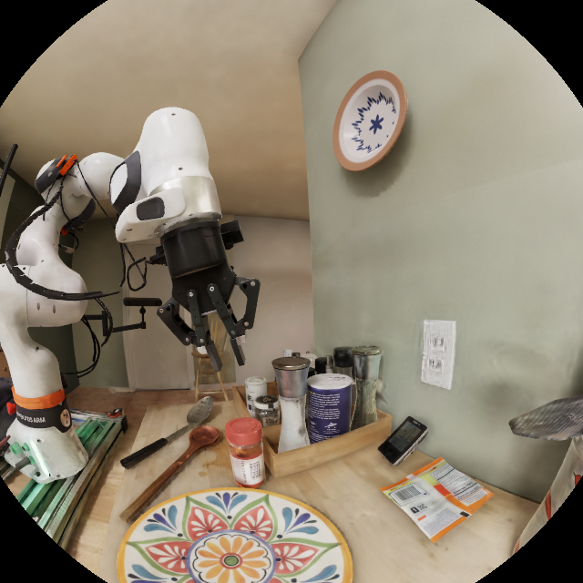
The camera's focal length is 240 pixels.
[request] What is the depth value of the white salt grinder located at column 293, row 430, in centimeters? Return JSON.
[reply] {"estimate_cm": 36.1}
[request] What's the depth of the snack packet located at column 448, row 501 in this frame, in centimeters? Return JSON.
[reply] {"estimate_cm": 17.1}
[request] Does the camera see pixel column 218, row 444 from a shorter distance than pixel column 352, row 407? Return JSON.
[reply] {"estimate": true}
